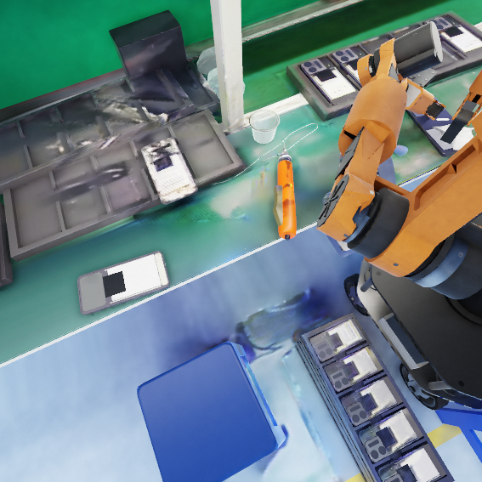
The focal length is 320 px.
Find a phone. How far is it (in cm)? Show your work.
Location: (389, 428)
Edge pixels: (364, 448), (414, 421)
Apparent size = √((414 - 364)² + (448 - 421)²) = 57 px
True size ≈ 16.6 cm
Depth = focal length · true size / apparent size = 320 · 16.6 / 57 = 93.2 cm
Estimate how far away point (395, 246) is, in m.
0.261
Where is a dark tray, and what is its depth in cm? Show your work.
Location: (108, 189)
Edge pixels: (6, 226), (226, 137)
Apparent size = √((226 - 6)² + (226 - 137)²) = 237 px
True size ≈ 48.8 cm
Depth = focal length · true size / apparent size = 320 · 48.8 / 237 = 65.9 cm
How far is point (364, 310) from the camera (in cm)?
117.9
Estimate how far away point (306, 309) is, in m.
1.248
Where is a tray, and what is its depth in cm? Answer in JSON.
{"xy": [107, 116], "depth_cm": 75.2}
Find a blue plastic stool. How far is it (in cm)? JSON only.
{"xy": [208, 416], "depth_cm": 74.1}
